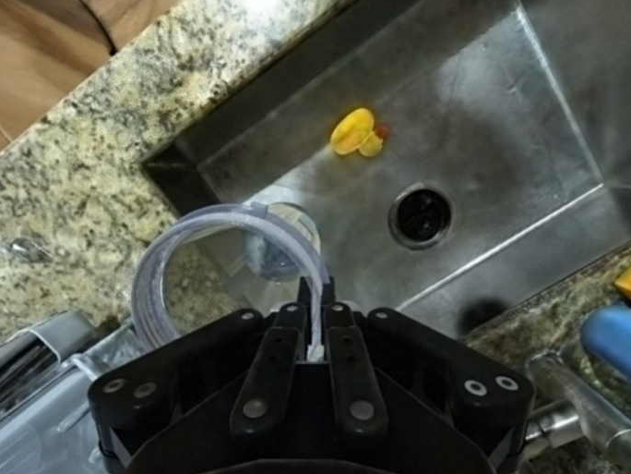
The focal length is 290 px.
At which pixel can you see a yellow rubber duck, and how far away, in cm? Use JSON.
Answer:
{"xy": [356, 130], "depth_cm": 39.2}

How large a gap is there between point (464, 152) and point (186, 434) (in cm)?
49.6

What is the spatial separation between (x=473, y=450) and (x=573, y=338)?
39.5cm

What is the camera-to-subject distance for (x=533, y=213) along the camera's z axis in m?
0.463

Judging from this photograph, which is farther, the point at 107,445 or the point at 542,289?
the point at 542,289

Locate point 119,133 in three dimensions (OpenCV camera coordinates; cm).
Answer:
(-20.6, -11.0, 31.2)

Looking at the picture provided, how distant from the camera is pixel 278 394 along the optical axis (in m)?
0.075

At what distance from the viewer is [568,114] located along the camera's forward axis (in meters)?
0.424

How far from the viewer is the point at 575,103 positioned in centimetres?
40.6

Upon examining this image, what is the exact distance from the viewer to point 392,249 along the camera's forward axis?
0.493 m

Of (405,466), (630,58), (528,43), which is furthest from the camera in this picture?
(528,43)

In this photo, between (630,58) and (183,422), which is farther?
(630,58)

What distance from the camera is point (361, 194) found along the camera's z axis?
47.3cm

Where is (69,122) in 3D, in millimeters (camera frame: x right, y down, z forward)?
(-257, -121, 312)

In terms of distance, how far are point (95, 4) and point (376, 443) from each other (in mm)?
1530

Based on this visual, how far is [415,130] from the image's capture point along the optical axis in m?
0.445

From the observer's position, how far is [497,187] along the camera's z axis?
0.459m

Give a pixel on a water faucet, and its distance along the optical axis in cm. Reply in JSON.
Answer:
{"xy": [613, 426], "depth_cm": 25.3}
